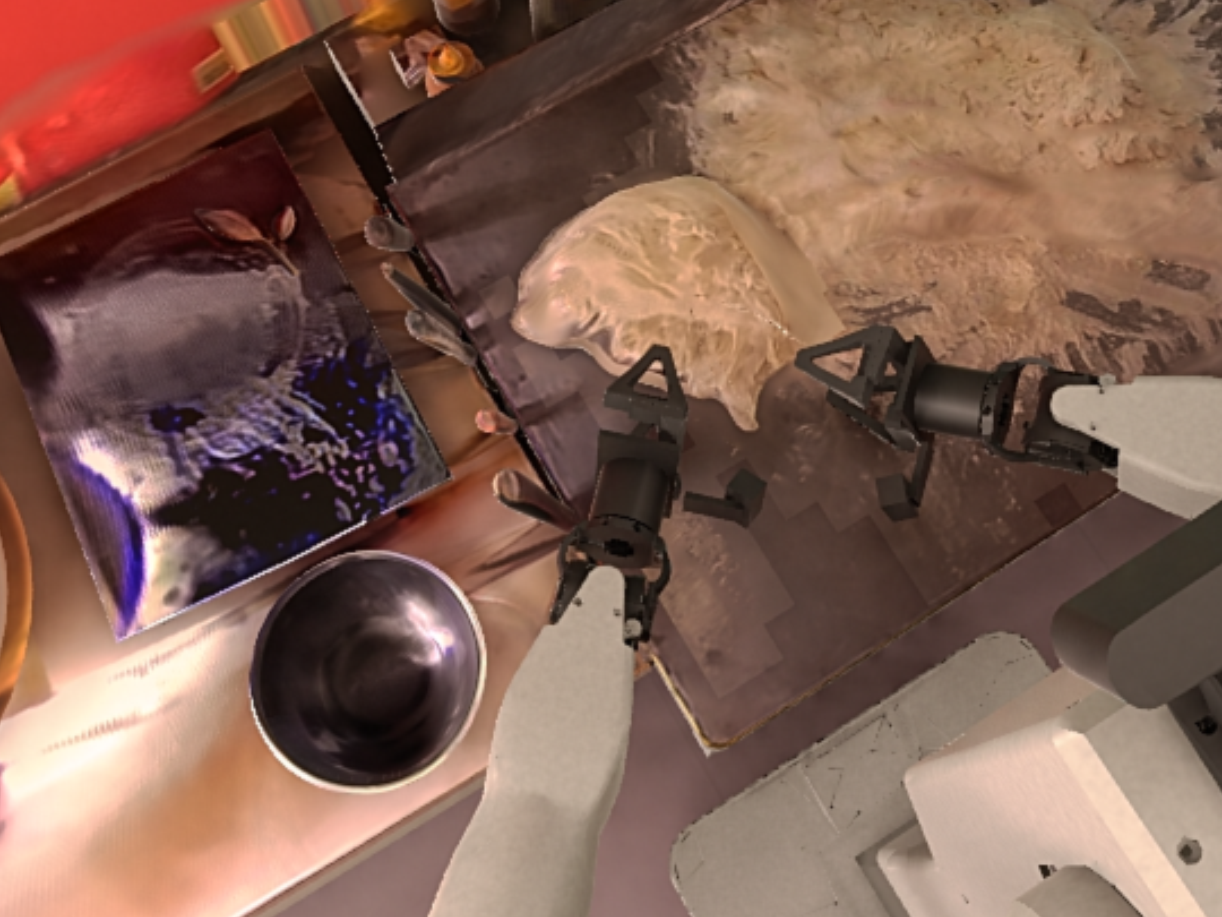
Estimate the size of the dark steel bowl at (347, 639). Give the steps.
Real size ≈ 18.8 cm
Edges: (367, 550), (367, 794)
Apparent size = 794 - 550 = 244 px
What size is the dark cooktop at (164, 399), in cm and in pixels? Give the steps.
Real size ≈ 29.5 cm
Edges: (47, 456), (363, 303)
Apparent size = √((363 - 47)² + (456 - 303)²) = 351 px
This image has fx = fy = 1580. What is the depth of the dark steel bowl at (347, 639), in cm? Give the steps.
Depth = focal length · real size / apparent size = 1580 · 18.8 / 244 = 121.7 cm
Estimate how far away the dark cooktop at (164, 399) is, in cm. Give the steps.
Depth = focal length · real size / apparent size = 1580 · 29.5 / 351 = 132.8 cm
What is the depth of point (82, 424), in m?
1.358
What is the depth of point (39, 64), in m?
1.323
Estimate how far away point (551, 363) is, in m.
1.421
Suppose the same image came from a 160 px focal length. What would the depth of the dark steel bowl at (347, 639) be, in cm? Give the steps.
Depth = focal length · real size / apparent size = 160 · 18.8 / 244 = 12.3 cm
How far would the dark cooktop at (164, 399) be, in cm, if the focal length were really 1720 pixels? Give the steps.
Depth = focal length · real size / apparent size = 1720 · 29.5 / 351 = 144.6 cm
